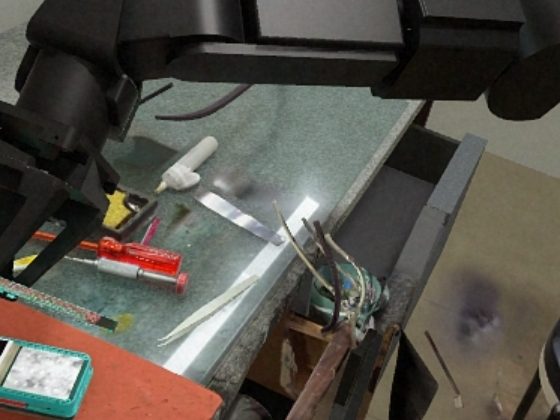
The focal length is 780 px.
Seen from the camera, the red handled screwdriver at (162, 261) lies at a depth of 65.9 cm.
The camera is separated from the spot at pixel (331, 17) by 49.2 cm.
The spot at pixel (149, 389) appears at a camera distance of 56.6 cm.
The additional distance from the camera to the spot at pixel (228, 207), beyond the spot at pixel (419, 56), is 26.0 cm.
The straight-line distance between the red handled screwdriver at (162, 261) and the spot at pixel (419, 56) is 28.2 cm.
